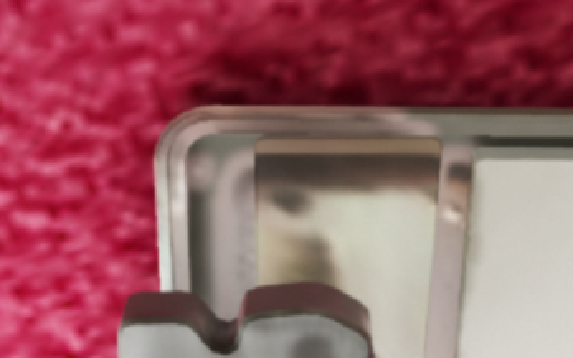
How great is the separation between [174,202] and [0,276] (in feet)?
0.083

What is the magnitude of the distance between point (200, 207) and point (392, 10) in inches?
1.05

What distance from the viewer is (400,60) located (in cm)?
10.8

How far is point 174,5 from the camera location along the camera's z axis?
105 mm

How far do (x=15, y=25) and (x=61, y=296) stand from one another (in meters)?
0.031

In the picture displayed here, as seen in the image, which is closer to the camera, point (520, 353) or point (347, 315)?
point (347, 315)

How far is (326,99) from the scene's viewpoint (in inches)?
4.31

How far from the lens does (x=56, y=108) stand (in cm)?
11.0

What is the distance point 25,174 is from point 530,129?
0.050m

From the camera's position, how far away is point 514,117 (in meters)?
0.102

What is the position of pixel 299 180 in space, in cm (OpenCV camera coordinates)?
(0.1, 0.0, 10.8)

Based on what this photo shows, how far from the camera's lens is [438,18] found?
0.350 ft

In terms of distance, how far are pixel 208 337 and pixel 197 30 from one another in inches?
1.22

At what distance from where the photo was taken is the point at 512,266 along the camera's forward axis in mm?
110

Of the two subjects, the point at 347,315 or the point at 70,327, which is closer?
the point at 347,315

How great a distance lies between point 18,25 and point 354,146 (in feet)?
0.112

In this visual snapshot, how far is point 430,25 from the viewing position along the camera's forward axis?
0.107m

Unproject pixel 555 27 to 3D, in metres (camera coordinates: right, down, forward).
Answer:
(0.025, -0.014, 0.107)

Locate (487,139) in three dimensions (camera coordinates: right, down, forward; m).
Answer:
(0.019, -0.004, 0.107)

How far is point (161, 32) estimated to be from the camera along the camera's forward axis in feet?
0.347
